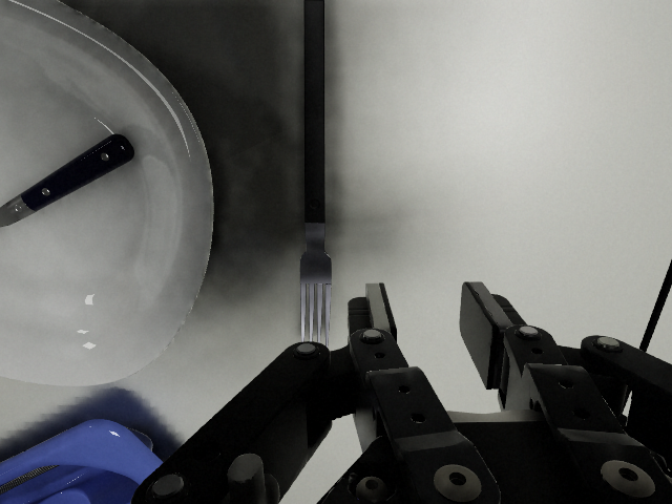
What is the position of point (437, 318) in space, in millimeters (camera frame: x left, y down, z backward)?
(-67, 44, -295)

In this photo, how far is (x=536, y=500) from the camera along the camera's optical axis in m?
0.072

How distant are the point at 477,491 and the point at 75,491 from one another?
1.292 ft

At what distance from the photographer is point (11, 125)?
9.50 inches

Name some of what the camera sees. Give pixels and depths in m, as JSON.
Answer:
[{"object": "black handled fork", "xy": [313, 11], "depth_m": 0.217}, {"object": "black handled spoon", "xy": [90, 166], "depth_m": 0.241}]

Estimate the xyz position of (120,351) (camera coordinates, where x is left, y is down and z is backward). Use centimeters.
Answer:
(12.7, 5.9, -26.8)

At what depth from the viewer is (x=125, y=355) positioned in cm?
26.7

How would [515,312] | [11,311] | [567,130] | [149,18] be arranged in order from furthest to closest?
1. [11,311]
2. [567,130]
3. [149,18]
4. [515,312]

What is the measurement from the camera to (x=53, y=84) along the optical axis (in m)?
0.228

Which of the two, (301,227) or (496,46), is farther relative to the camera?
(301,227)

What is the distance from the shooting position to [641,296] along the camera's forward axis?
286 mm

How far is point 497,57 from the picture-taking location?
0.749 feet

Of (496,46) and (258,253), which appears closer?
(496,46)

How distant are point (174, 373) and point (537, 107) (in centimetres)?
28.3

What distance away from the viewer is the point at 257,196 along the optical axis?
0.261 metres

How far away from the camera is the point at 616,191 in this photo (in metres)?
0.257

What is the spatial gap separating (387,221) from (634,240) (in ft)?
0.496

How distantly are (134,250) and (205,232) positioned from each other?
0.065 m
